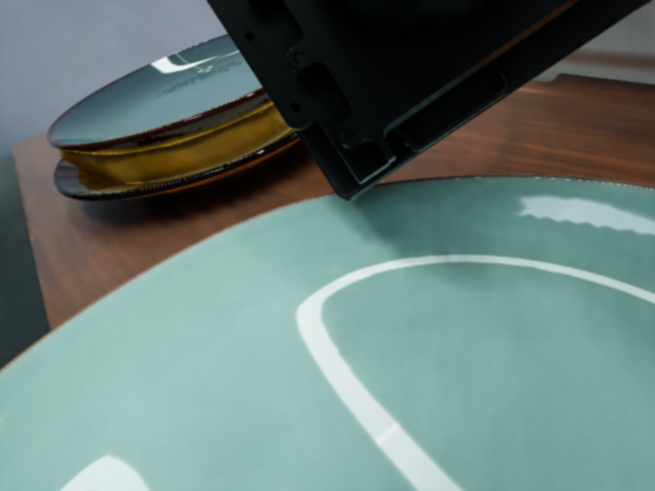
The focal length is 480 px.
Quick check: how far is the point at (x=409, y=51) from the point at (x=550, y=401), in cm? Approximately 7.6 cm.
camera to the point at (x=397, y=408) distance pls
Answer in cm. Approximately 10.0 cm.
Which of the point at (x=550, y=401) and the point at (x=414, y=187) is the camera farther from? The point at (x=414, y=187).
